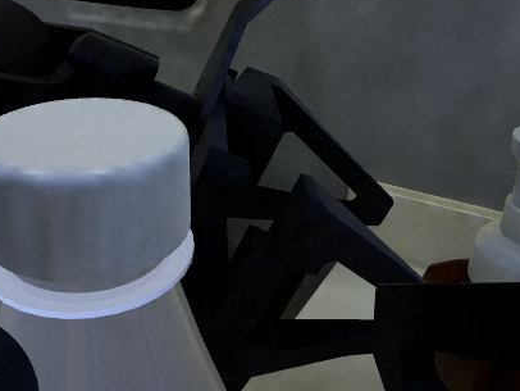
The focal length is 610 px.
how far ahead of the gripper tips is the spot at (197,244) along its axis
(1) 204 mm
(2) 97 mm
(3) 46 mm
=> (2) 97 mm
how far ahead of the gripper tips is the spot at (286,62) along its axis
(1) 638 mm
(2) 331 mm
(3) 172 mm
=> (2) 331 mm
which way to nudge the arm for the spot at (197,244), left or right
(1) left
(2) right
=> (2) right
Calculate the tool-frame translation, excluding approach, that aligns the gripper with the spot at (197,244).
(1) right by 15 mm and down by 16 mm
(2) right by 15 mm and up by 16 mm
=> (1) right by 15 mm and down by 16 mm
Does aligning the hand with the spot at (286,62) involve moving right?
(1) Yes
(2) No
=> (1) Yes
